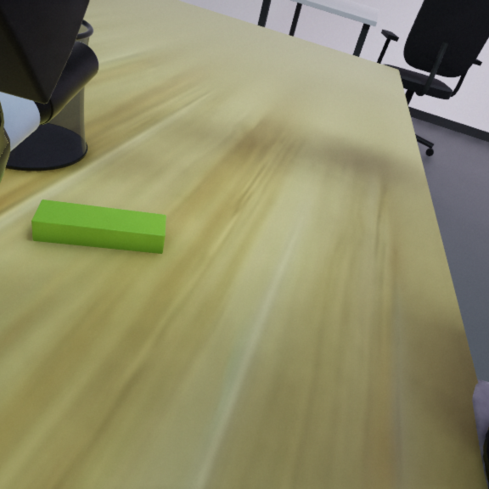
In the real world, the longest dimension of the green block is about 0.07 meters.
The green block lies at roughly 0.25 meters from the camera.
